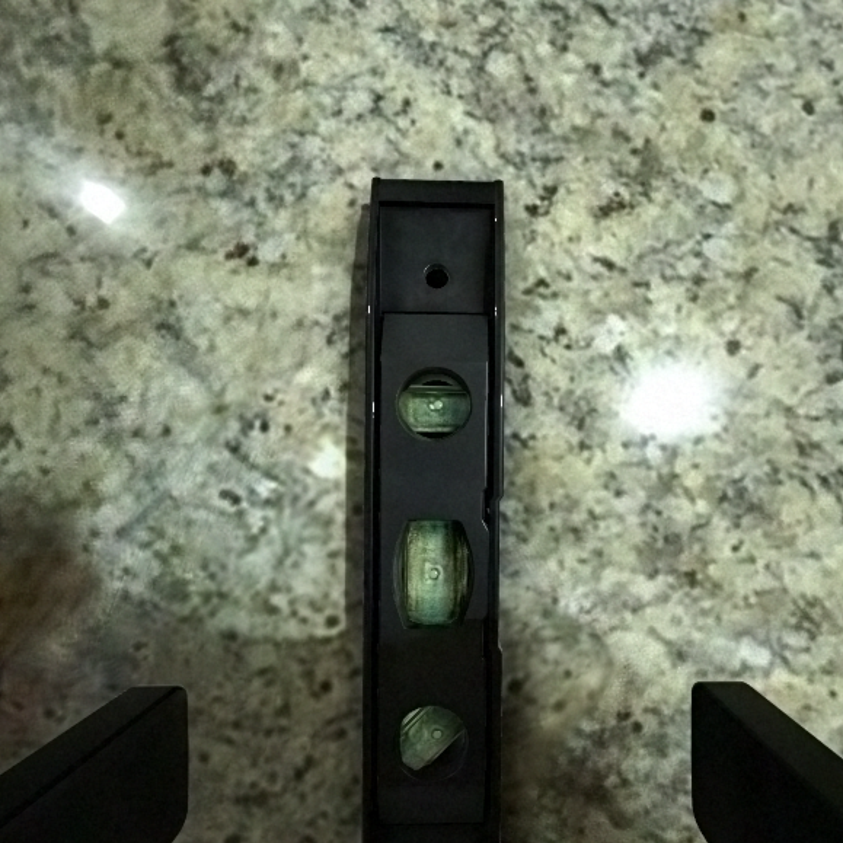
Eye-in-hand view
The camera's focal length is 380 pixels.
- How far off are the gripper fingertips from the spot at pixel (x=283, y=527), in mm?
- 79 mm
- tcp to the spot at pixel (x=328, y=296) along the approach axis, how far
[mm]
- 54 mm
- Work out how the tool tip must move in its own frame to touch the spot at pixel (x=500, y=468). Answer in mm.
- right by 13 mm / up by 41 mm / forward by 39 mm
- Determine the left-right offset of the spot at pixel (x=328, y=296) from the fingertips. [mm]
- left by 40 mm
